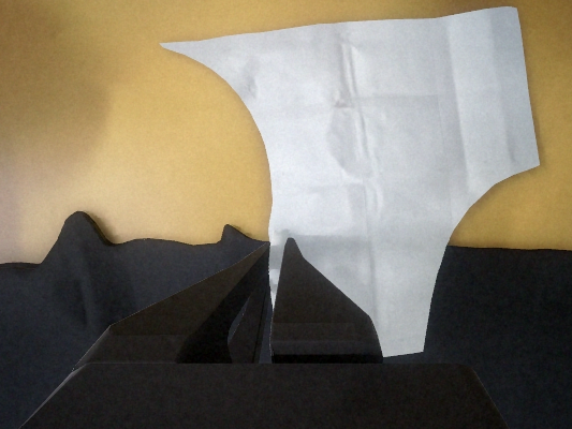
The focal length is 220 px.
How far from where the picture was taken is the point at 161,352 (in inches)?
1.64

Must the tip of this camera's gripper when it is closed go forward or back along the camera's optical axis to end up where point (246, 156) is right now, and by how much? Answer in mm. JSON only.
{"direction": "forward", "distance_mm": 22}

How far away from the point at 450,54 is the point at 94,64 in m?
0.215

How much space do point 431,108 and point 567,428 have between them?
215 millimetres

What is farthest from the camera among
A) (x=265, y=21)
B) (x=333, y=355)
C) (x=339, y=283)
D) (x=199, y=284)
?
(x=265, y=21)

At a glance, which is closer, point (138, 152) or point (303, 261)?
point (303, 261)

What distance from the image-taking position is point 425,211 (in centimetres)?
11.9

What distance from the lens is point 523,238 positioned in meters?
0.125

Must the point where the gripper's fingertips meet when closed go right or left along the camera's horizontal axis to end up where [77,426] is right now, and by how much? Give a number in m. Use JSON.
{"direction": "left", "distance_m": 0.028}

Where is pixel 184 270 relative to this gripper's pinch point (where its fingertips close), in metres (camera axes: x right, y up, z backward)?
(-0.058, -0.015, -0.023)

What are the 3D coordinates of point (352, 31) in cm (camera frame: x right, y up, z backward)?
(4.0, 10.7, -12.8)

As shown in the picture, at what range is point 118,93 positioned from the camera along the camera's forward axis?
5.83 inches

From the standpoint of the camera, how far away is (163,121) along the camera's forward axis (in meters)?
0.146

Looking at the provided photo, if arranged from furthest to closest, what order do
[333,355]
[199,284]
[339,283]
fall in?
1. [339,283]
2. [199,284]
3. [333,355]

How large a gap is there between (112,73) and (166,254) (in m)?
0.115

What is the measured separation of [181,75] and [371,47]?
0.115 meters

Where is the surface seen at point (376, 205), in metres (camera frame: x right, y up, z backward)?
(0.049, 0.005, -0.115)

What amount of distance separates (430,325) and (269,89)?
0.566 feet

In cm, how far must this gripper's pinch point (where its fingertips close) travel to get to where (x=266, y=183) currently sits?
4.4

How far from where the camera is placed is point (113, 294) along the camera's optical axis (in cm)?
14.4

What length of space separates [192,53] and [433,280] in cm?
19.4

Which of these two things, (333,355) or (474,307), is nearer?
(333,355)

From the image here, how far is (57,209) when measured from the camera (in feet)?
0.504

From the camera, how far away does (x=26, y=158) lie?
0.155 metres

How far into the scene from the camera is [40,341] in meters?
0.143

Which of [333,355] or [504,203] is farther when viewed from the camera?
[504,203]

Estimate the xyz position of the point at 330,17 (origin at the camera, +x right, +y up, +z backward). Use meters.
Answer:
(0.028, 0.120, -0.134)
